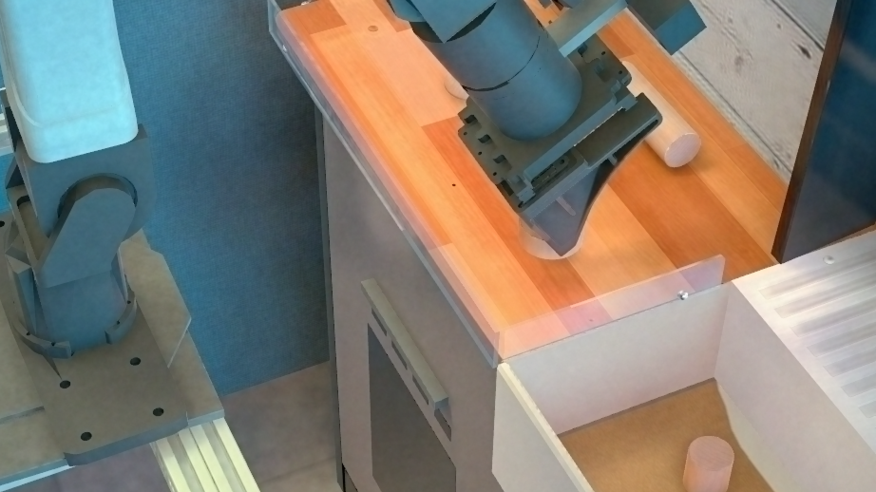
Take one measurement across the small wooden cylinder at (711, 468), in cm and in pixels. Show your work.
Physical size ≈ 2.8 cm
Edges: (686, 463), (730, 472)
Apparent size = √((730 − 686)² + (472 − 463)²) = 45 px
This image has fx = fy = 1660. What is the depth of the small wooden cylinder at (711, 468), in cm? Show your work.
Depth = focal length × physical size / apparent size = 1660 × 2.8 / 45 = 103.3 cm
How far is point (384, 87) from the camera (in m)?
1.205
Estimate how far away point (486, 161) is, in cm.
97.1
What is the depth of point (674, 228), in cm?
109.6
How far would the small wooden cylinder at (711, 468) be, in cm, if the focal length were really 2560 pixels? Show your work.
Depth = focal length × physical size / apparent size = 2560 × 2.8 / 45 = 159.3 cm
